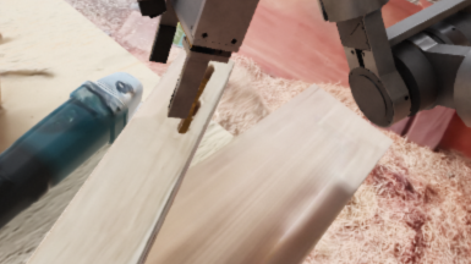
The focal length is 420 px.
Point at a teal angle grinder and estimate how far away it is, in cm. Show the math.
Position in the image: (63, 128)
Opposite edges: (22, 135), (61, 181)
Apparent size = √((61 - 22)² + (181 - 135)²) = 60 px
True size ≈ 6.7 cm
Depth = focal length × true size / apparent size = 420 × 6.7 / 60 = 46.9 cm
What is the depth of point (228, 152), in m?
0.563
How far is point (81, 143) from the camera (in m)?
0.490
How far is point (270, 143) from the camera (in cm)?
60.5
